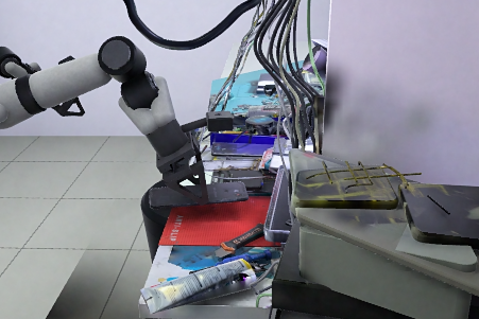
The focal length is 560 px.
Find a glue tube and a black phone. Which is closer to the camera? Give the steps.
Glue tube: pixel (194, 291), depth ~ 72.2 cm
Black phone: pixel (219, 190), depth ~ 96.8 cm
Depths: 72.2 < 96.8
Answer: glue tube
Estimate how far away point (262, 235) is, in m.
0.890
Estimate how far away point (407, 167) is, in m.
0.633
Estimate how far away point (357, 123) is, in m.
0.617
